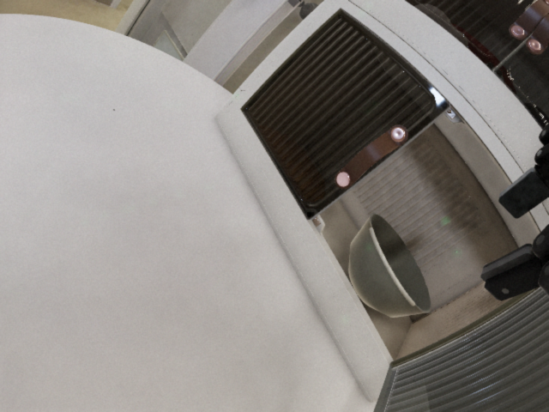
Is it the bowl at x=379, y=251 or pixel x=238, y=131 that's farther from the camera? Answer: pixel x=238, y=131
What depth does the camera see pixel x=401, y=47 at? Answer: roughly 0.249 m
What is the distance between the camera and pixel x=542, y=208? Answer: roughly 0.168 m
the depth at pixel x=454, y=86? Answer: roughly 0.220 m
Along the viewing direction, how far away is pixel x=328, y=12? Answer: roughly 0.301 m
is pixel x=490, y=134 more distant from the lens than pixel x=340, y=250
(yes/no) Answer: no
